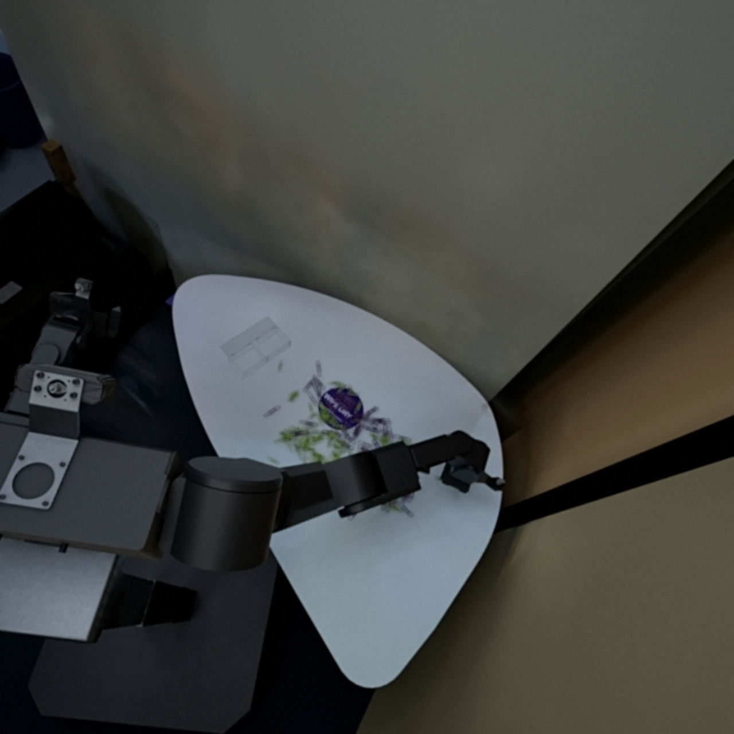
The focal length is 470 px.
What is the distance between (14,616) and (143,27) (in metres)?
1.23

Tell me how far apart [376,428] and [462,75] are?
810 mm

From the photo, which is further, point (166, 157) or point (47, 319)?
point (47, 319)

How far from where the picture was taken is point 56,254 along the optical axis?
1661 millimetres

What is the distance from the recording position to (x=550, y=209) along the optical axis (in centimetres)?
89.5

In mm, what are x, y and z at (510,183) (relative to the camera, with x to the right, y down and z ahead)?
(271, -347, 894)

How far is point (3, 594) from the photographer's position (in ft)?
1.82

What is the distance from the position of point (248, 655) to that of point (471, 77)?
1.57m

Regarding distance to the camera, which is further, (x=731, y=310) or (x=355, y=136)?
(x=355, y=136)

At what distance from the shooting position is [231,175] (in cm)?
128.5

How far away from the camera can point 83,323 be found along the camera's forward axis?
1025 millimetres

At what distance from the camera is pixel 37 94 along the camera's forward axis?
1.61 metres

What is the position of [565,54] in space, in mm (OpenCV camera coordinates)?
(293, -462, 700)

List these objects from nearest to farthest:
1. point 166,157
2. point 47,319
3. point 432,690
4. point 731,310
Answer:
point 731,310 < point 432,690 < point 166,157 < point 47,319

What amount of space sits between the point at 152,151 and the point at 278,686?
1.78 meters

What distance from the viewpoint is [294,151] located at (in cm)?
110.0

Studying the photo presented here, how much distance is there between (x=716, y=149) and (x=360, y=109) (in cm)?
60.8

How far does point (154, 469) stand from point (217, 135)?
38.53 inches

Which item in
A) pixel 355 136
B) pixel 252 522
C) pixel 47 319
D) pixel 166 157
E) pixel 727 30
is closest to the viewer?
pixel 252 522

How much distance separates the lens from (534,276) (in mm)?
1029

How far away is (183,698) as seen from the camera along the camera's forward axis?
1338 millimetres

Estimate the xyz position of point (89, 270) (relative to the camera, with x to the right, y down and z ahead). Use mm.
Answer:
(-980, -339, 1672)

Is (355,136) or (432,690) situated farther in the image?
(432,690)
